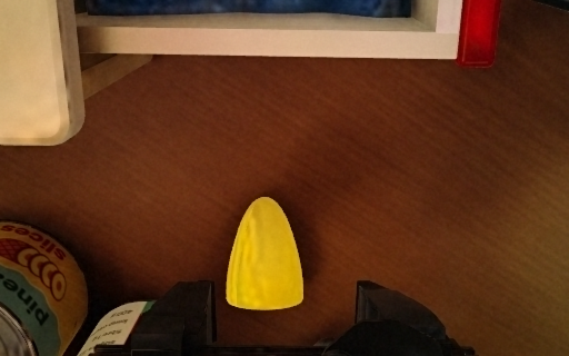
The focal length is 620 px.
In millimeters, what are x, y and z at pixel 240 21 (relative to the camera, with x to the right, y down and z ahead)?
(-11, -41, 163)

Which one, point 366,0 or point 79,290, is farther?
point 79,290

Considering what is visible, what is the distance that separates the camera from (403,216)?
0.253 meters

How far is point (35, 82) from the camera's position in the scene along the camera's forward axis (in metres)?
0.139

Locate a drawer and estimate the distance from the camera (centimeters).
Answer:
[465, 28], 14.3 centimeters

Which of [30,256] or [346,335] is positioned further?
[30,256]

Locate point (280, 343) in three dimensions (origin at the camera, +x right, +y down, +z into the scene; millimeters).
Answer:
(-2, 73, 276)

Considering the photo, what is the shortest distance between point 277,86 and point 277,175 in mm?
36

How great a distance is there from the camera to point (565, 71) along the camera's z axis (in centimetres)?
23.0

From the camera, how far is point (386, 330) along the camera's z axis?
144 mm

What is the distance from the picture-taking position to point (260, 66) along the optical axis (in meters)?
0.236

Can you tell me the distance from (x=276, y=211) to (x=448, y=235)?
72 mm

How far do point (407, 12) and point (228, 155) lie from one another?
0.320ft

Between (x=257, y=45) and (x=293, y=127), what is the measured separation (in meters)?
0.097

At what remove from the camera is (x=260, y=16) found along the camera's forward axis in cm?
18.1

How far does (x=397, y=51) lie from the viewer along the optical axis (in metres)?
0.146

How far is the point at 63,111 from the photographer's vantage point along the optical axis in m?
0.141

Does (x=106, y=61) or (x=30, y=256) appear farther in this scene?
(x=30, y=256)
